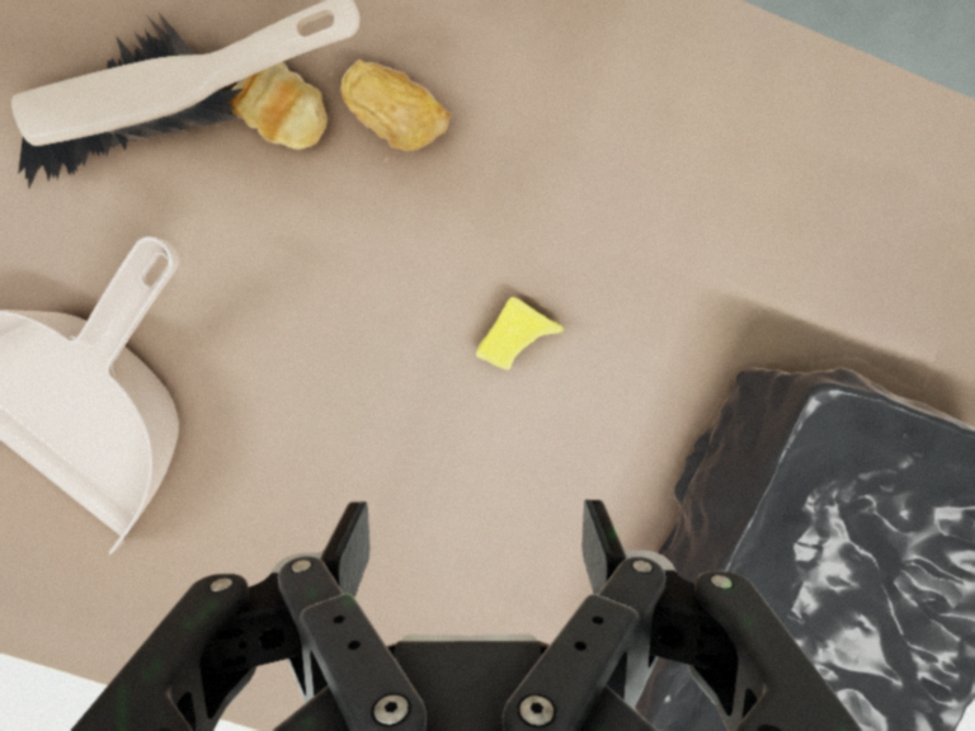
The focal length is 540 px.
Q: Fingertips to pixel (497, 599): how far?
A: About 15.4 inches.
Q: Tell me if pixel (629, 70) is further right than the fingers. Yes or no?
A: Yes.
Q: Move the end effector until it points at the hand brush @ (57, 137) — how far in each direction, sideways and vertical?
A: Left: 12.4 inches, up: 6.6 inches.
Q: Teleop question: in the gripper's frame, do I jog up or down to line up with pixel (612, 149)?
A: Up.
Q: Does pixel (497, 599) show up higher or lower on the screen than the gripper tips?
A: Lower.
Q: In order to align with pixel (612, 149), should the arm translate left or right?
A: Right.
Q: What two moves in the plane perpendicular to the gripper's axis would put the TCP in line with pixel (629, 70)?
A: Right: 4.6 inches, up: 8.9 inches.
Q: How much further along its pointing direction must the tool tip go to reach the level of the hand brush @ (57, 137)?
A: About 10.0 inches.
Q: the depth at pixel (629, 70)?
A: About 17.2 inches.
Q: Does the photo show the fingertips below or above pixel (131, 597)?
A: Above.
